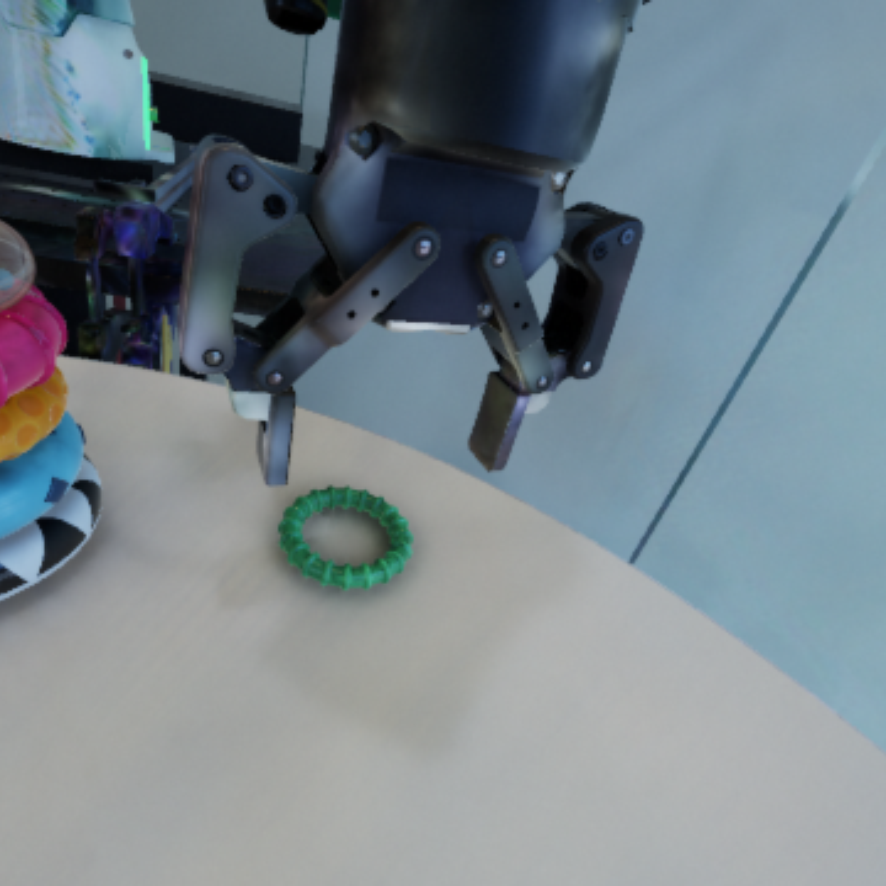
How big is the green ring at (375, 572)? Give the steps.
Actual span ≈ 6.1 cm
Opposite edges: (280, 537), (412, 537)
Apparent span = 412 - 280 = 132 px
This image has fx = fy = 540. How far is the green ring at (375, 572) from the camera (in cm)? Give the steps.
Depth = focal length × actual span / apparent span = 540 × 6.1 / 132 = 25.0 cm
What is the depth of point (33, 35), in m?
0.43
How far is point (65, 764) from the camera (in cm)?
15.9
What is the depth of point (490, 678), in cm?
21.1
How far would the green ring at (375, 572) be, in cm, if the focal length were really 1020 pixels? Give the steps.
Depth = focal length × actual span / apparent span = 1020 × 6.1 / 132 = 47.1 cm
